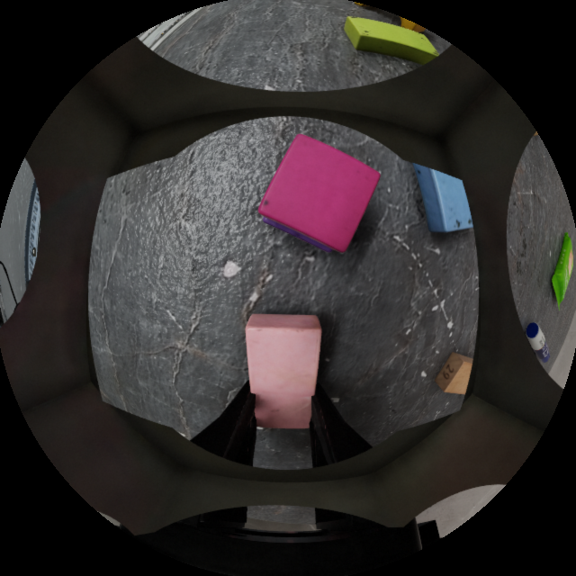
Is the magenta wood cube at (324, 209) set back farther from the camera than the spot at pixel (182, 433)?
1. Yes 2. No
2

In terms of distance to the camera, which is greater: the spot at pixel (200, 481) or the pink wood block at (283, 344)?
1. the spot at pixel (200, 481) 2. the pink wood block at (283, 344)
2

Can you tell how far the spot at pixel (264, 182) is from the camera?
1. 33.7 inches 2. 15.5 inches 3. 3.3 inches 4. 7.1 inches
3

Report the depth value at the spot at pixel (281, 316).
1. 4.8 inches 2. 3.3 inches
2

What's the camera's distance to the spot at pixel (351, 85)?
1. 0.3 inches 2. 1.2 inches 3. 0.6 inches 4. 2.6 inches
4

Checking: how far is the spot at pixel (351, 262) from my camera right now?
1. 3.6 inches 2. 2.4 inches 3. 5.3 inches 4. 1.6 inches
1

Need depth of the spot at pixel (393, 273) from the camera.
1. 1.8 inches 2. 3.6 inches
2

